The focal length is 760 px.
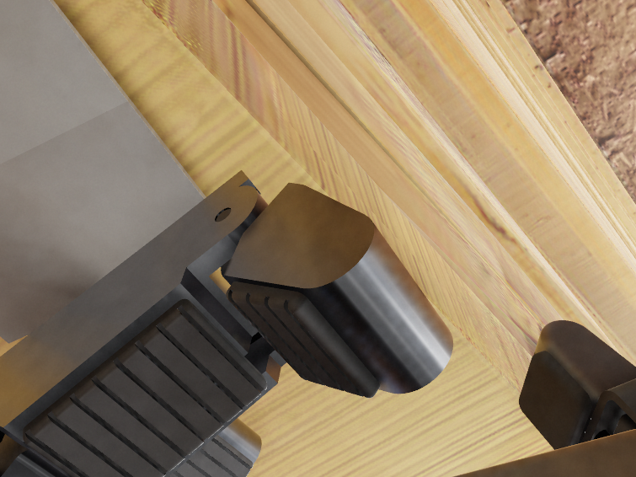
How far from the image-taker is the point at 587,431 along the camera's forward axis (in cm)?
16.4

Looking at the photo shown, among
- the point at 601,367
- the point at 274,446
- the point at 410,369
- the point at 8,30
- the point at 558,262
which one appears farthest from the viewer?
the point at 558,262

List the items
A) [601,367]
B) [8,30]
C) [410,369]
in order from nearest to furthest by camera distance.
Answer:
[410,369] < [8,30] < [601,367]

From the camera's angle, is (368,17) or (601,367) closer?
(601,367)

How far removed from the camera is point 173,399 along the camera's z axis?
0.112 meters

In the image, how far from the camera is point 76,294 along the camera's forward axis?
183 millimetres

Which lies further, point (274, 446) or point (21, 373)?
point (274, 446)

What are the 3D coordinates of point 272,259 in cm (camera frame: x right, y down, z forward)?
(-0.6, 0.3, 10.1)

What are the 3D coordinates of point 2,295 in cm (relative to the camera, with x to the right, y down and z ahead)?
(-7.2, 1.3, 18.1)

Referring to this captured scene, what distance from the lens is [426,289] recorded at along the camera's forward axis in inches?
8.00

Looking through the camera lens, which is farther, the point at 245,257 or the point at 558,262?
the point at 558,262

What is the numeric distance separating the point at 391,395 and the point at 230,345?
12.0 centimetres

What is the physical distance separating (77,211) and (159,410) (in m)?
0.070

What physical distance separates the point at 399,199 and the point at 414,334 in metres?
0.222

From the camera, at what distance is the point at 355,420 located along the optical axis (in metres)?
0.229

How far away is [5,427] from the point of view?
4.20 inches

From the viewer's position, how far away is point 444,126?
51.2 cm

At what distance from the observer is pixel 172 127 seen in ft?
0.529

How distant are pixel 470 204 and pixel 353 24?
0.143m

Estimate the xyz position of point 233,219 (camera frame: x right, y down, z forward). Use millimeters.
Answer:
(-12, -3, 113)

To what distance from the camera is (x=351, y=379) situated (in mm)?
102

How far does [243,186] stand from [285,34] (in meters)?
0.194

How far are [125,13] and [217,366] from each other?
0.072 meters
